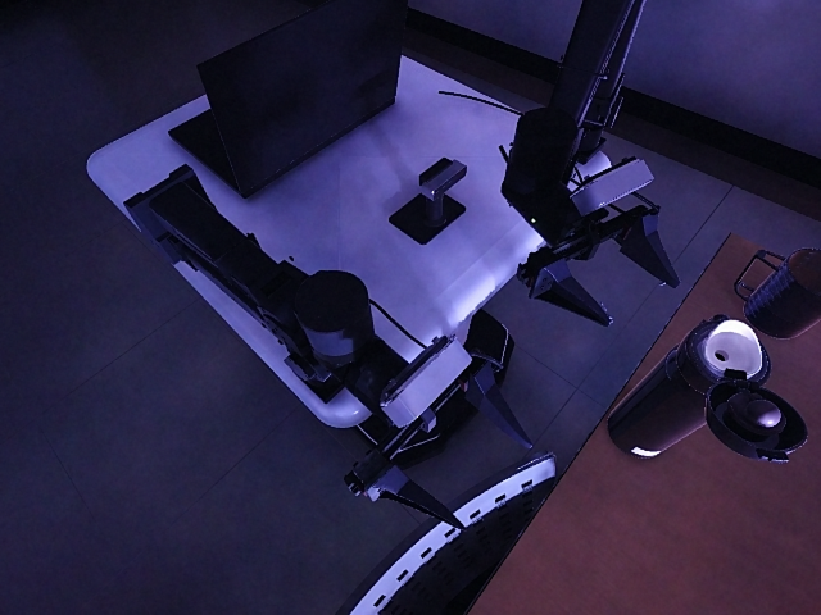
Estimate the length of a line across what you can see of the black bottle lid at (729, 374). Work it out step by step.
True size ≈ 12.5 cm
Edges: (701, 320), (776, 462)
Size in pixels = √((776 − 701)² + (462 − 320)²) = 161 px
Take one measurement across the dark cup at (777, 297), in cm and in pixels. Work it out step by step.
True size ≈ 11.1 cm
Edges: (777, 254), (777, 338)
Size in pixels = 338 − 254 = 84 px
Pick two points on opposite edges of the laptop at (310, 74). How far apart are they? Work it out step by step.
True size ≈ 46.9 cm
Edges: (188, 153), (406, 13)
Size in pixels = √((406 − 188)² + (153 − 13)²) = 259 px
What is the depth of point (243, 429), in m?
1.330
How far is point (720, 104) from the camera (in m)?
1.772
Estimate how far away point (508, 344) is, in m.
1.318
